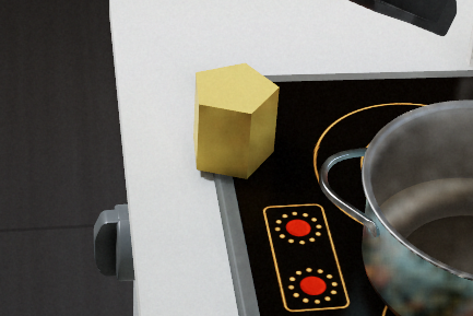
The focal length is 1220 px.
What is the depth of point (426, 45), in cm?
70.3
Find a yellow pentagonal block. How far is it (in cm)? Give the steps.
Location: (227, 149)
Endpoints: (232, 175), (238, 64)
Size in pixels = sqrt((238 - 232)^2 + (175 - 64)^2) = 111 px
Real size ≈ 5.3 cm
Depth = focal length * real size / size in pixels = 1220 * 5.3 / 111 = 58.3 cm
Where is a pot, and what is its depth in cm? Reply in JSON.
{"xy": [450, 225], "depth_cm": 57.5}
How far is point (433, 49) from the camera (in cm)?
70.0
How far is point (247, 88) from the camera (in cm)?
57.7
